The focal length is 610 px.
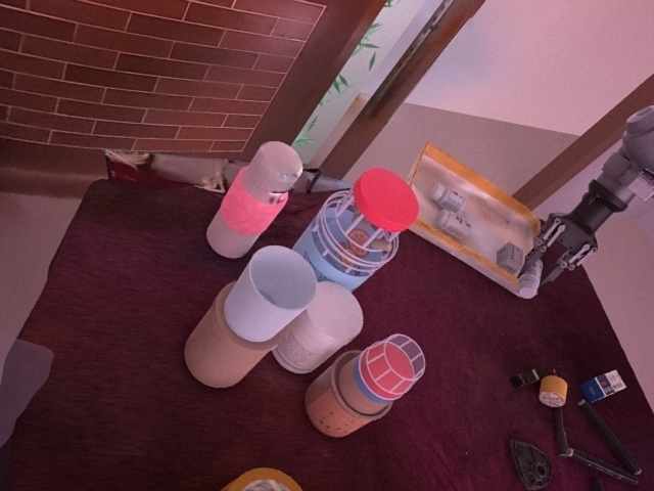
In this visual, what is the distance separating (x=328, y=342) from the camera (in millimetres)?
735

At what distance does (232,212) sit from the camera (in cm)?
79.0

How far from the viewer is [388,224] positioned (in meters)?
0.708

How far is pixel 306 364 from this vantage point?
78.7 cm

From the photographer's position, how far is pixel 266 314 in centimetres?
61.5

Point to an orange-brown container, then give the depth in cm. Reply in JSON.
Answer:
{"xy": [321, 404], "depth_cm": 75.4}

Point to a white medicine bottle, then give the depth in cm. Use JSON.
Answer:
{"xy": [457, 224], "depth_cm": 110.7}

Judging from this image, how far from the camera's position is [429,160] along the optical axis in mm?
1192

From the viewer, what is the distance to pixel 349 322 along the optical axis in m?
0.756

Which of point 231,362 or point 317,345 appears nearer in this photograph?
point 231,362

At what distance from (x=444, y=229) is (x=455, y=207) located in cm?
5.2

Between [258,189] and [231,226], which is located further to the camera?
[231,226]

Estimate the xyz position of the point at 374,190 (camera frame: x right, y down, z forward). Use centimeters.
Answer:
(5.6, -6.4, 72.0)

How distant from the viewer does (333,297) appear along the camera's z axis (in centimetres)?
76.6

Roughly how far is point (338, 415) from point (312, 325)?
0.114 m

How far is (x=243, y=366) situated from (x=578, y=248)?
60.5cm

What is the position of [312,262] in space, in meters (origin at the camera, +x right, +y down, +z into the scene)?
(-0.019, 0.021, 0.781)

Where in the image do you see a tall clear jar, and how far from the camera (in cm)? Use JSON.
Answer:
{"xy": [333, 238], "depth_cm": 73.8}

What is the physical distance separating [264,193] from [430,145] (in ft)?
1.671

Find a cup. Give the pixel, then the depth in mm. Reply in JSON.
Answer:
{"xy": [222, 338], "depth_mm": 660}

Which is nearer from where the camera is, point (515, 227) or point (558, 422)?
point (558, 422)
